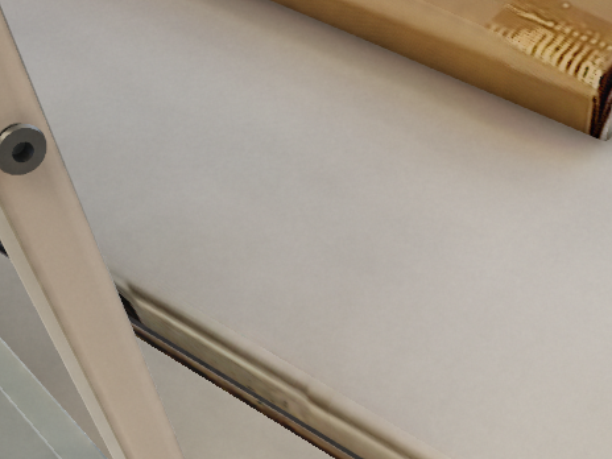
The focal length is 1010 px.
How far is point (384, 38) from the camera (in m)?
0.738
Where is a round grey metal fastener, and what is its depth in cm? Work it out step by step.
Position in the image: (13, 141)
Endpoints: (19, 124), (19, 175)
Size in pixels = 175 - 124 = 51 px
Actual size ~ 1.1 cm
Distance = focal length * actual size / size in pixels = 1010 * 1.1 / 51 = 21.8 cm
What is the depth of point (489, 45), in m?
0.681
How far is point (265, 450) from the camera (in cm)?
53.3
